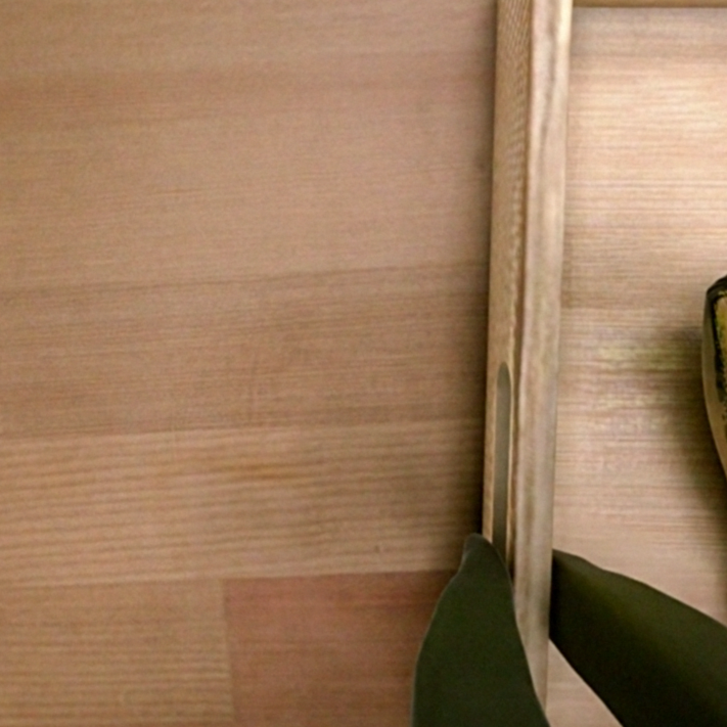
**Question:** Work out how far point column 466, row 589 is from the camera's viewpoint. (in millimetres)
**Answer:** I'd estimate 111 millimetres.

**Question:** Let me know the depth of point column 35, row 338. (in millimetres)
**Answer:** The camera is 163 millimetres from point column 35, row 338.

**Question:** Guess how far point column 606, row 512 is from the lens. (in millimetres)
**Answer:** 155 millimetres.

**Question:** Looking at this photo, is point column 638, row 198 or point column 421, row 687 farther from where the picture was taken?
**Answer:** That's point column 638, row 198.

**Question:** Straight-line distance, point column 638, row 198 to point column 45, row 112 in millimetres?
**Answer:** About 166 millimetres, straight-line.

**Question:** In the actual world, point column 421, row 687 is how far from point column 466, row 589 in millimetres?
**Answer:** Close to 35 millimetres.

**Question:** What's the range from the camera to point column 45, row 112 in millimetres?
**Answer:** About 159 millimetres.

